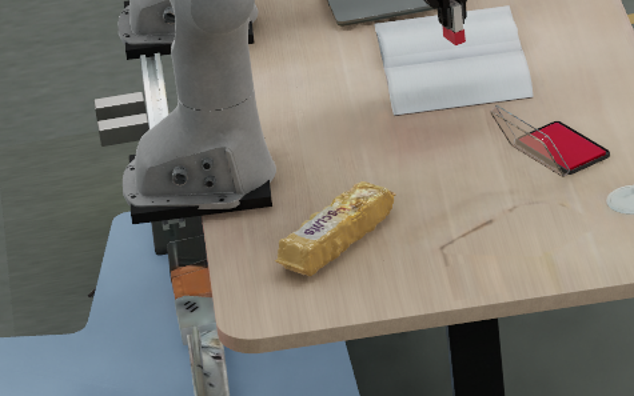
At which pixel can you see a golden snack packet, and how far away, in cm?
(335, 218), 416.5 cm

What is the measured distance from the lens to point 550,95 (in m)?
4.488

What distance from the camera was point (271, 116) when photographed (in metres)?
4.524

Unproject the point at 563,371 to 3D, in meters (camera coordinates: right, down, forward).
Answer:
(0.420, 0.295, 5.090)

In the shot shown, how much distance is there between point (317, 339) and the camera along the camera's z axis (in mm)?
4025

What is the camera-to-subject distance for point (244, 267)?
4170 mm

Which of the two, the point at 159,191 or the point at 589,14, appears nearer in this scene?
the point at 159,191

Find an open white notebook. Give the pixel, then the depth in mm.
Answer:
(470,70), 4574 mm

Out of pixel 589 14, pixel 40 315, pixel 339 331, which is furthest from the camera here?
pixel 40 315

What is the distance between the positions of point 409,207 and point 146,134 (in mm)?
404

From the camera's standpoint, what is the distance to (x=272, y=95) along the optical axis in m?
4.580

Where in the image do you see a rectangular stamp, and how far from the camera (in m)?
[455, 34], 4.477 m

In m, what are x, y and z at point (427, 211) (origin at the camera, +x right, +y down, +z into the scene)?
(0.157, 0.019, 4.244)

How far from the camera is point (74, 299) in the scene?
5451 millimetres

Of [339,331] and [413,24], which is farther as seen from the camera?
[413,24]

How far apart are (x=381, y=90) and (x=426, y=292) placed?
1.887 ft

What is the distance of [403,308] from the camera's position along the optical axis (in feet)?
13.249

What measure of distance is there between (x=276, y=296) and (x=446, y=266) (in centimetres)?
23.7

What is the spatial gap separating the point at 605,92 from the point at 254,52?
1.903ft

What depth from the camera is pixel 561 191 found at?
4.251 metres
